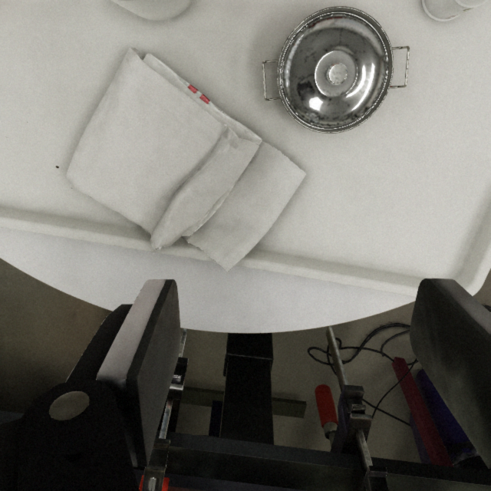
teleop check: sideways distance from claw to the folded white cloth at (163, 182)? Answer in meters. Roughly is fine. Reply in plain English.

0.10 meters left, approximately.

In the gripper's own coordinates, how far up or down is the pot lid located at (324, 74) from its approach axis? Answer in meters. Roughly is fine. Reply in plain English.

The gripper's vertical error to the pot lid located at (324, 74), expressed in its own frame, is 0.06 meters up.

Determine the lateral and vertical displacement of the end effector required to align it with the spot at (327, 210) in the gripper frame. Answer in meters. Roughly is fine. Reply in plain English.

The in-plane displacement from the gripper axis to the spot at (327, 210) amounts to 0.08 meters right and 0.07 meters down.

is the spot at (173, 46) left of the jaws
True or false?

True

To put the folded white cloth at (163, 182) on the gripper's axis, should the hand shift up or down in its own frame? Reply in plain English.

For pointing at the folded white cloth at (163, 182), the required vertical shift in the gripper's frame is down.

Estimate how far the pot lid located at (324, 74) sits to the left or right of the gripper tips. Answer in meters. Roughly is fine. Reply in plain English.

For the pot lid located at (324, 74): 0.05 meters right.

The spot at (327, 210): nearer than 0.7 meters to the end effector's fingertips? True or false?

True

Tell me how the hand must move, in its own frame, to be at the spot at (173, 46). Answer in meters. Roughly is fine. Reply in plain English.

In the end effector's own frame, reaching the spot at (173, 46) takes a move of 0.08 meters left, 0.09 meters up and 0.31 meters forward.

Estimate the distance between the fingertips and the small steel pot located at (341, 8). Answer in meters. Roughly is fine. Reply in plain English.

0.30 meters.

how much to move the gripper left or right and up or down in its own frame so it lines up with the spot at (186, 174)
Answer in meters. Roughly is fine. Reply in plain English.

The in-plane displacement from the gripper axis to the spot at (186, 174) amounts to 0.07 meters left and 0.03 meters down.

